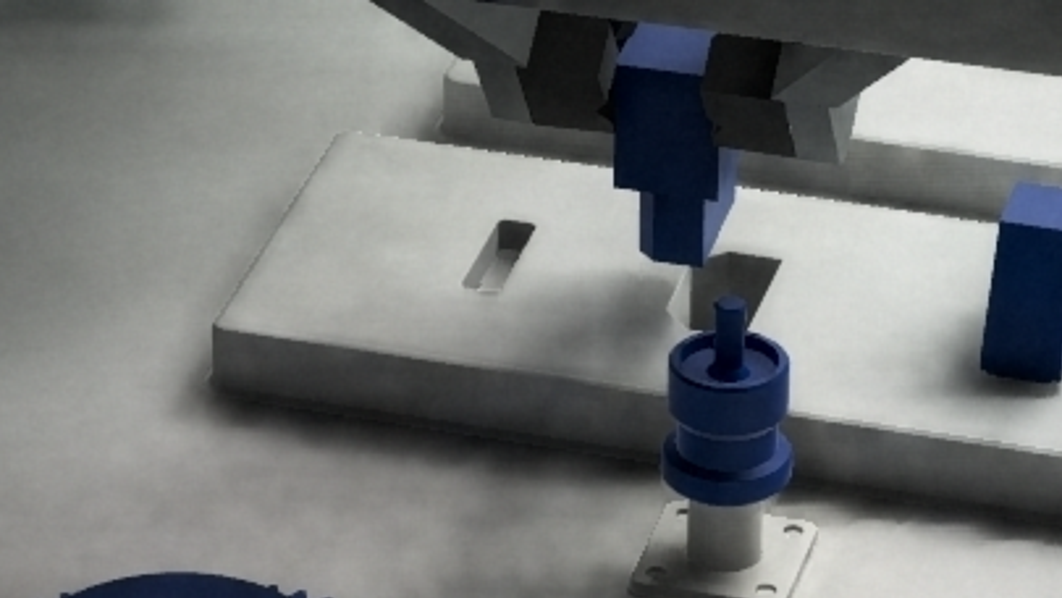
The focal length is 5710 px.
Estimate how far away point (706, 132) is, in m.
0.64
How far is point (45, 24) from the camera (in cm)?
73.3
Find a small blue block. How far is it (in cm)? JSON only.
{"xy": [1044, 234], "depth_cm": 64.4}
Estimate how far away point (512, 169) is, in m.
0.69
